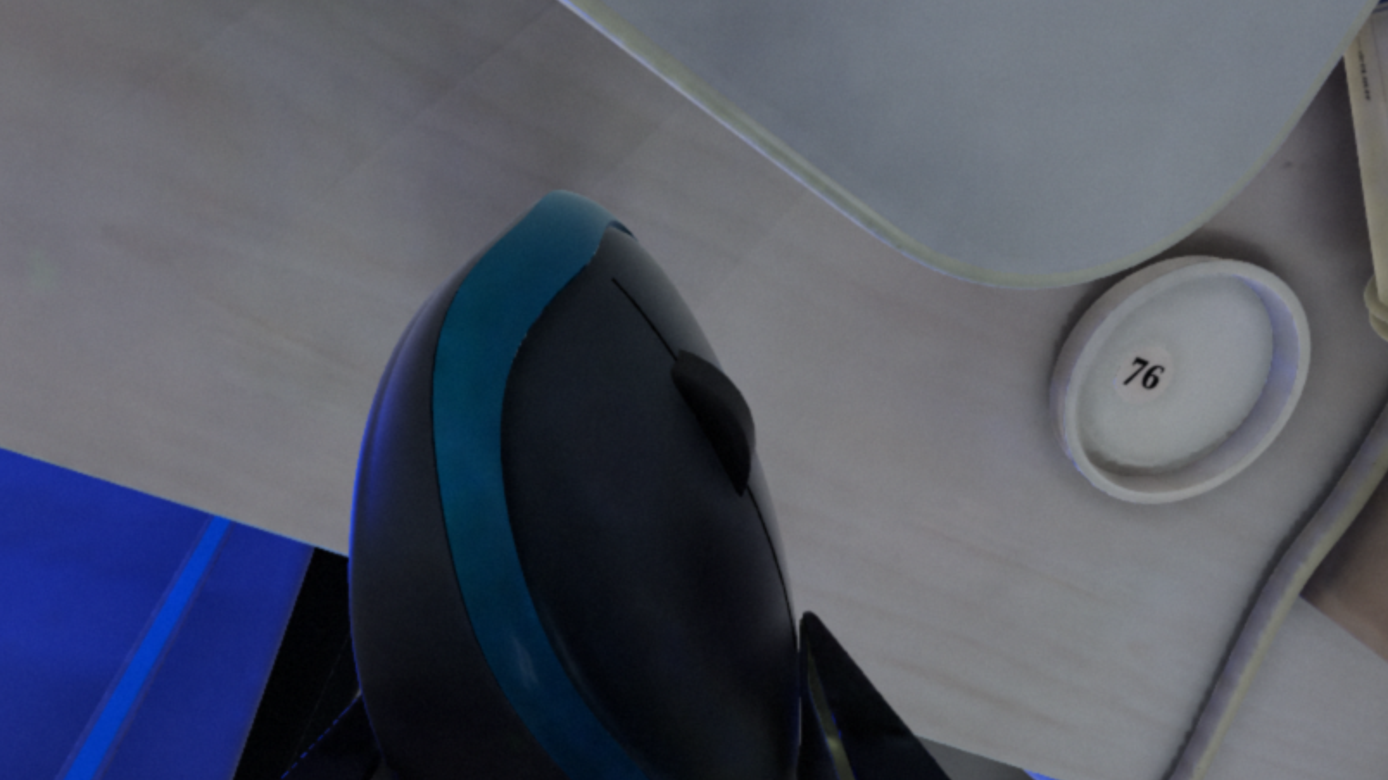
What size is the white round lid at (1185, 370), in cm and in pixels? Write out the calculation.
Physical span: about 6.7 cm
Opposite edges: (1081, 474), (1279, 277)
Span in pixels = sqrt((1279 - 1081)^2 + (474 - 277)^2) = 279 px
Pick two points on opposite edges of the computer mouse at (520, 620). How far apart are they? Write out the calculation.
Physical span: about 4.2 cm
Opposite edges: (355, 661), (785, 556)
Span in pixels = sqrt((785 - 355)^2 + (661 - 556)^2) = 443 px
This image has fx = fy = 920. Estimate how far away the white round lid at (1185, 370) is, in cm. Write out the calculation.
Depth = focal length * physical span / span in pixels = 920 * 6.7 / 279 = 22.1 cm
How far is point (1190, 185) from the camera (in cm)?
15.8
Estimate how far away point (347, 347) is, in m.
0.21
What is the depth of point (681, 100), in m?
0.20
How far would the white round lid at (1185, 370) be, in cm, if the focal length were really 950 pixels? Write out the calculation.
Depth = focal length * physical span / span in pixels = 950 * 6.7 / 279 = 22.8 cm
